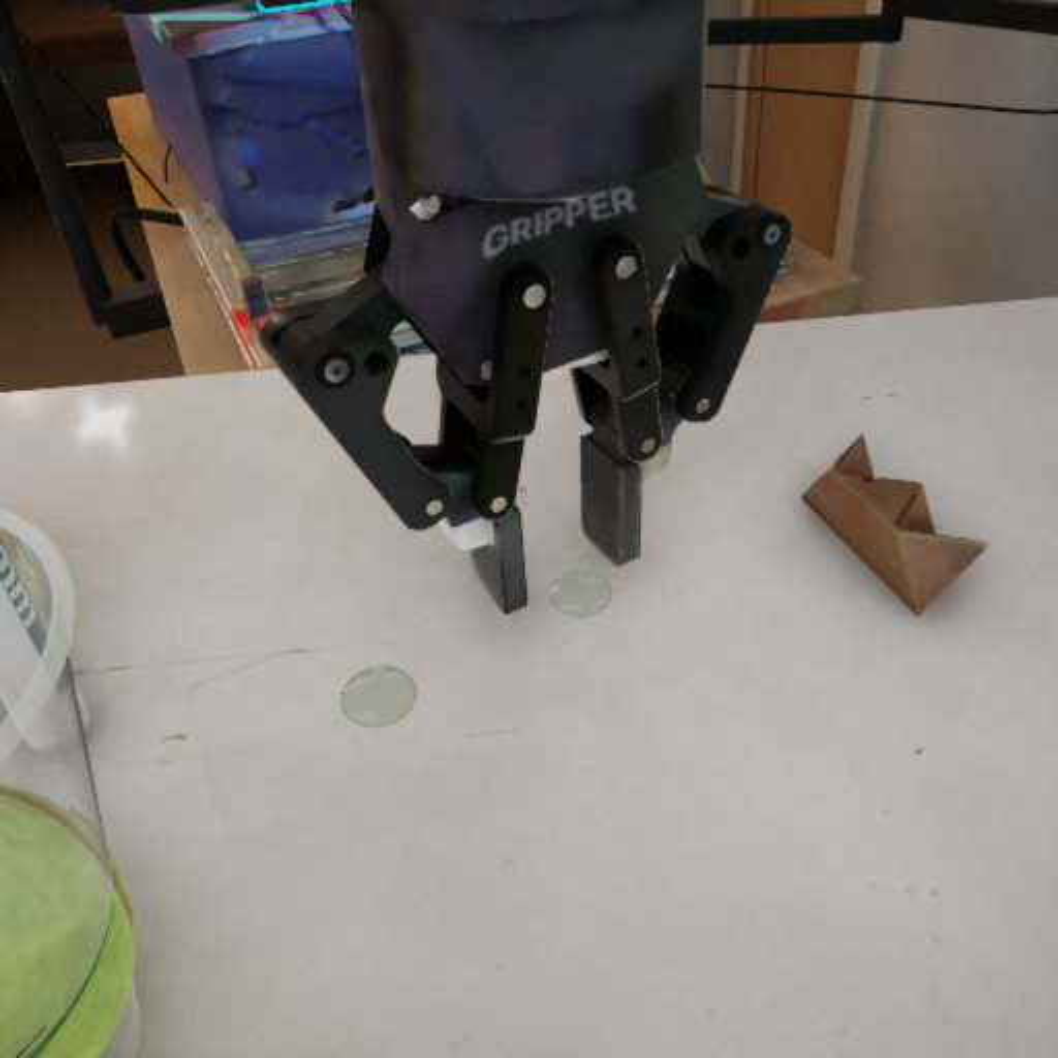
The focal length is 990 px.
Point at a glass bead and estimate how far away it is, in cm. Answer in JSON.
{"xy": [575, 585], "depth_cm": 29.6}
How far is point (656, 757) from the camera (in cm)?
25.5
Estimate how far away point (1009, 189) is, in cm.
154.7
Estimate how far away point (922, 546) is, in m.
0.28
